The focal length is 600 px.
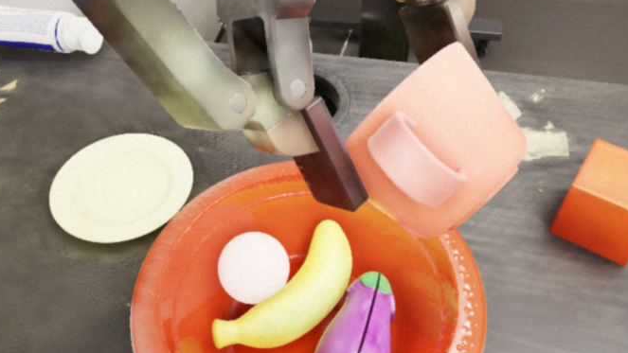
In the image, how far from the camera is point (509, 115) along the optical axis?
0.18m

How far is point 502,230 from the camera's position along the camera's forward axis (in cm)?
38.4

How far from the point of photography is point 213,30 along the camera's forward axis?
1724mm

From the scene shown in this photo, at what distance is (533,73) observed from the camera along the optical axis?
163.9cm

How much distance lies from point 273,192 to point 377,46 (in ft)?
1.62

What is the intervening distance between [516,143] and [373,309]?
157 mm

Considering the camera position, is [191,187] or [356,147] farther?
[191,187]

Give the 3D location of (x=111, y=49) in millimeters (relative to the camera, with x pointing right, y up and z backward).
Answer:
(-175, 110, -512)

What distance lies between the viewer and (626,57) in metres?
1.68

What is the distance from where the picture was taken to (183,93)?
0.15m

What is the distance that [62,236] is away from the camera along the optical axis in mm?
384

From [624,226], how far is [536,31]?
1.56 meters

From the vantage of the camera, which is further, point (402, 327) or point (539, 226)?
point (539, 226)

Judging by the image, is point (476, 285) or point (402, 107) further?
point (476, 285)

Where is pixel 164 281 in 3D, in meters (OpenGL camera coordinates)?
(-0.076, -0.053, -0.303)

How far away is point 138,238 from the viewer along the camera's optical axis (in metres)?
0.38

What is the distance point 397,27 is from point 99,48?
1.311 feet
